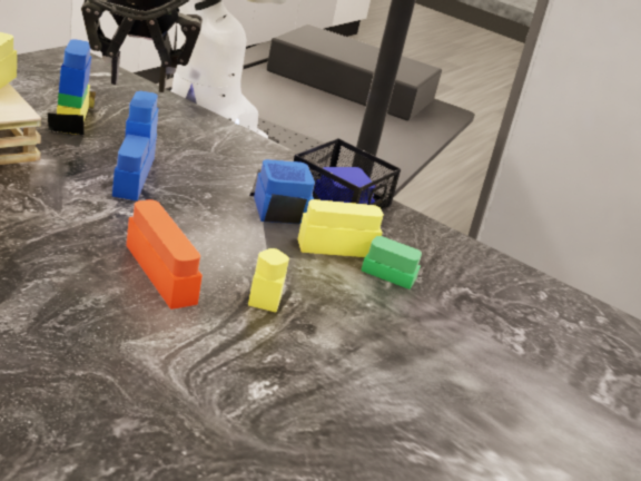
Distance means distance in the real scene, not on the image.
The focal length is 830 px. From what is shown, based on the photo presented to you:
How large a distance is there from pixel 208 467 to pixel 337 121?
4.070ft

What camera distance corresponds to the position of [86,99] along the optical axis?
119.8 cm

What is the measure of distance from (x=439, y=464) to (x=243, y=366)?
0.681 feet

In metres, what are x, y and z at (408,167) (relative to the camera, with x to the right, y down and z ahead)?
(0.181, -0.149, 1.703)

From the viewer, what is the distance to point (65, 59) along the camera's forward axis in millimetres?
1109

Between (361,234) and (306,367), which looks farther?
(361,234)

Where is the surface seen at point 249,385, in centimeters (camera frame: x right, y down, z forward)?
(-6.7, 13.7, 78.7)

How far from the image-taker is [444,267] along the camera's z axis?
1.05 m

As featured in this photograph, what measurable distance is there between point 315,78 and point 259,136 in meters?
0.74

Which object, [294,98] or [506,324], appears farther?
[294,98]

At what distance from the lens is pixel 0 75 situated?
108.8 centimetres

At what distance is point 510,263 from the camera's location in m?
1.09

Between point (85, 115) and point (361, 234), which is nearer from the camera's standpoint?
point (361, 234)

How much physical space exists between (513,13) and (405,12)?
1376 mm

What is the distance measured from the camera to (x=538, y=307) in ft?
3.32

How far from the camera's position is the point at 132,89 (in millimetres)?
1338

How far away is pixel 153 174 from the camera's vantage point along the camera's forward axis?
1107mm
